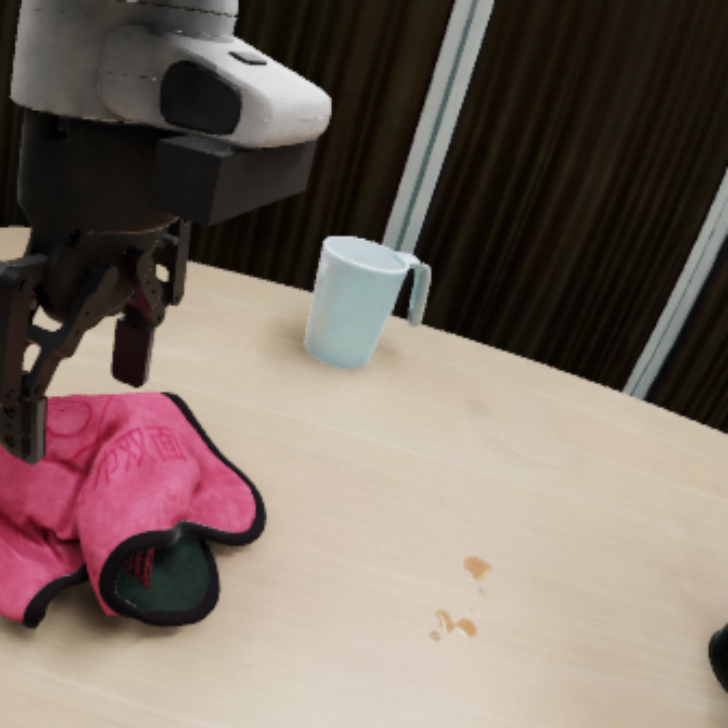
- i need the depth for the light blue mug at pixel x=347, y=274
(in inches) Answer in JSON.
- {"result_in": 22.7}
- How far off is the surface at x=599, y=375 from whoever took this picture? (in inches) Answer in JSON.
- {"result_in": 47.3}
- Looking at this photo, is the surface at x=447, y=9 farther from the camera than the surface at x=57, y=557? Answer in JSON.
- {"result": true}
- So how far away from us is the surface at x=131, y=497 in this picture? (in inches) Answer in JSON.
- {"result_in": 12.3}
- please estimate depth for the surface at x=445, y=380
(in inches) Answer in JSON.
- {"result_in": 26.4}
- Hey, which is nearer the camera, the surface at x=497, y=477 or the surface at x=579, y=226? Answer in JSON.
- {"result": "surface at x=497, y=477"}
